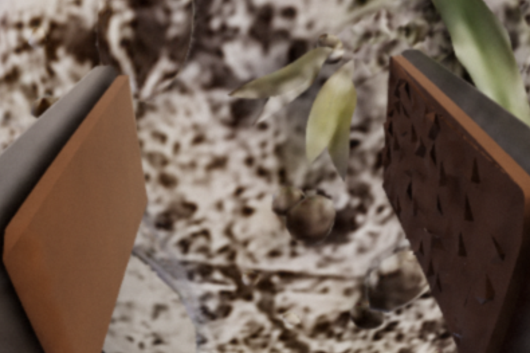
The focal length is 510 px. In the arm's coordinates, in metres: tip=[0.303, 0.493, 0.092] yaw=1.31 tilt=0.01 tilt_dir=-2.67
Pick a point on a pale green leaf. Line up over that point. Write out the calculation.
Pale green leaf: pixel (337, 120)
Where the gripper would land: (257, 64)
Offset right in the picture ≈ 0.019 m
Offset up in the picture ≈ -0.014 m
Picture right, in the arm's axes = (cos(yaw), sin(yaw)) = (cos(1.31), sin(1.31)) = (0.258, 0.966)
Picture up, in the arm's axes = (-sin(yaw), cos(yaw)) = (-0.966, 0.258)
Move = offset right * picture right + offset up * picture up = 0.019 * (0.258, 0.966) + (-0.014) * (-0.966, 0.258) = (0.018, 0.015) m
Target = tip + move = (0.303, 0.493) + (0.018, 0.015) = (0.321, 0.508) m
Length of the move = sqrt(0.018^2 + 0.015^2) = 0.023 m
Lined up already (within 0.02 m)? 0.023 >= 0.02, so no
